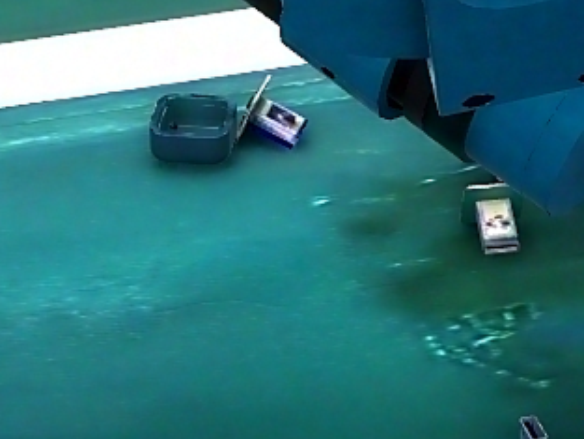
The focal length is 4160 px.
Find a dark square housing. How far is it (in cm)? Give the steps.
Pixel: (172, 135)
Endpoints: (149, 128), (236, 128)
Size in the image = 236 - 149 = 87 px
Actual size ≈ 3.3 cm
Depth = focal length * actual size / size in the image = 4160 * 3.3 / 87 = 157.8 cm
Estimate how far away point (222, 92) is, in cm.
162.3
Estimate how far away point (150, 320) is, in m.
1.500
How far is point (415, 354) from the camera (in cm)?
147.1
